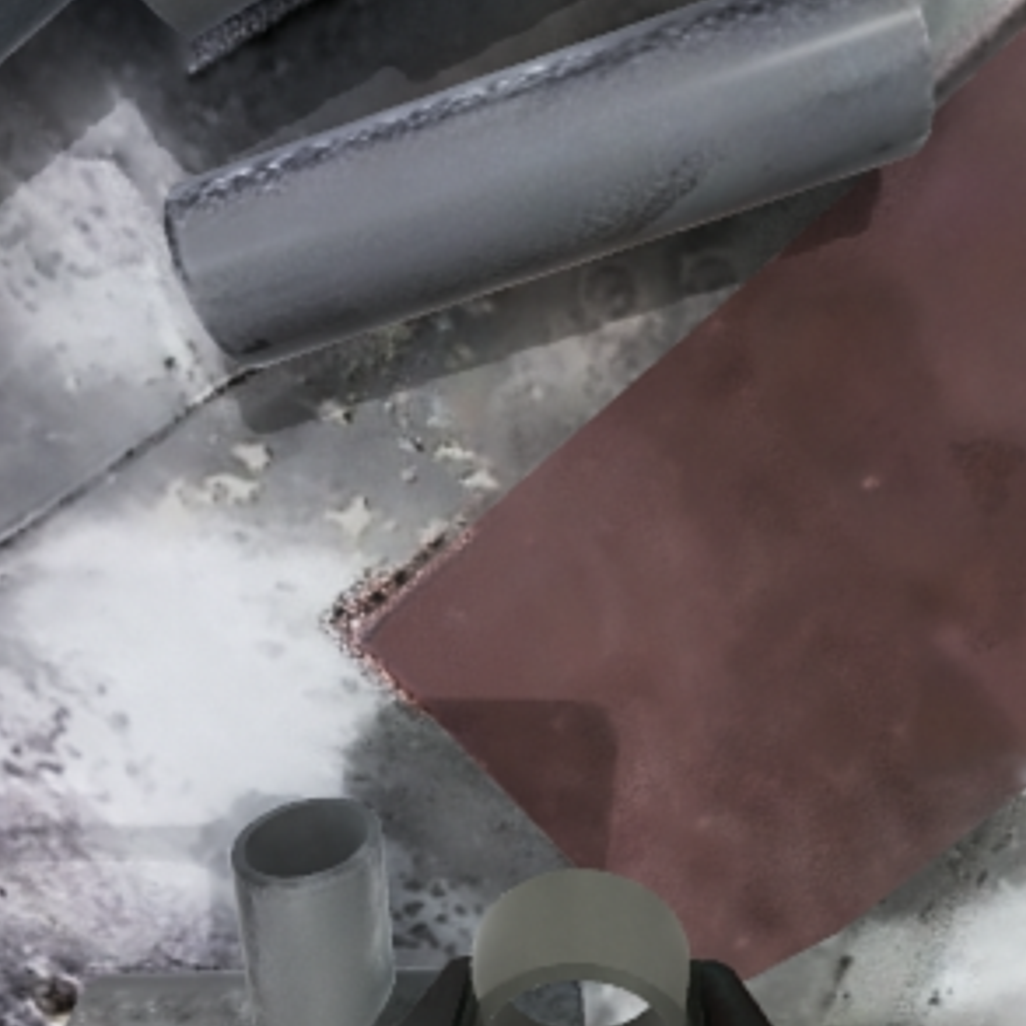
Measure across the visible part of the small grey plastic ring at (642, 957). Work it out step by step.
Actual size ≈ 1.8 cm
Edges: (477, 992), (686, 992)
Size in the image = 686 − 477 = 209 px
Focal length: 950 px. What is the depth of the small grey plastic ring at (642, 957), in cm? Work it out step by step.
Depth = focal length × actual size / size in the image = 950 × 1.8 / 209 = 8.2 cm
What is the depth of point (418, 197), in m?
0.118
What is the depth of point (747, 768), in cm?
16.5
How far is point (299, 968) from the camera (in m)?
0.152
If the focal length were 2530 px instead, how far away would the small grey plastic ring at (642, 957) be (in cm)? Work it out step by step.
Depth = focal length × actual size / size in the image = 2530 × 1.8 / 209 = 21.8 cm
